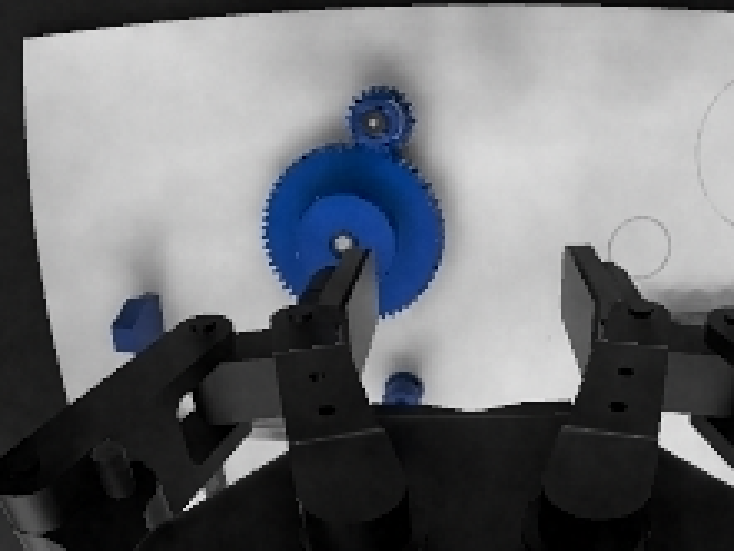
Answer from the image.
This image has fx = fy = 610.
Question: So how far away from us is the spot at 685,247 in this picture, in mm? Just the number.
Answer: 195

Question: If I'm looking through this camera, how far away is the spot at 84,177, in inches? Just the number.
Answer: 9

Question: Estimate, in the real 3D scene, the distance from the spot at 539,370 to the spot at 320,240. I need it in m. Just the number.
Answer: 0.09

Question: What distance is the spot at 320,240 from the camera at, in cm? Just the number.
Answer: 19

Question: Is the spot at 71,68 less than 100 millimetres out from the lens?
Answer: No

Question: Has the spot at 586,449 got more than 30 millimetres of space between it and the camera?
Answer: Yes

